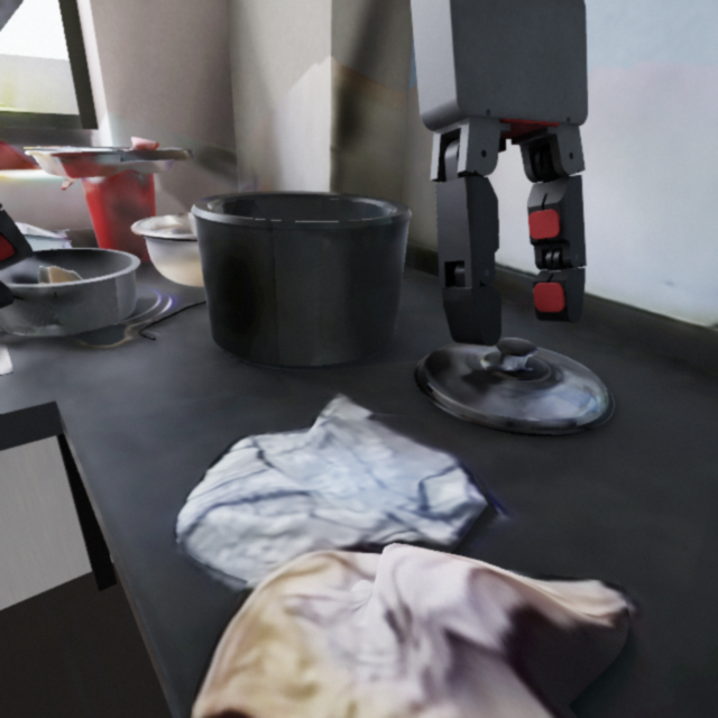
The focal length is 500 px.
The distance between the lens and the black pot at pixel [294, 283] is 47.8 cm.
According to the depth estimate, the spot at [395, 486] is 35.6 cm from the camera.
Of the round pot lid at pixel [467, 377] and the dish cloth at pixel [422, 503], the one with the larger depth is the round pot lid.
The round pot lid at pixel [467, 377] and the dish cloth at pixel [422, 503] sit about 17.4 cm from each other.
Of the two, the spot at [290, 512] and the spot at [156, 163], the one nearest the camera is the spot at [290, 512].
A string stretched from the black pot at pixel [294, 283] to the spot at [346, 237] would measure 6.6 cm.
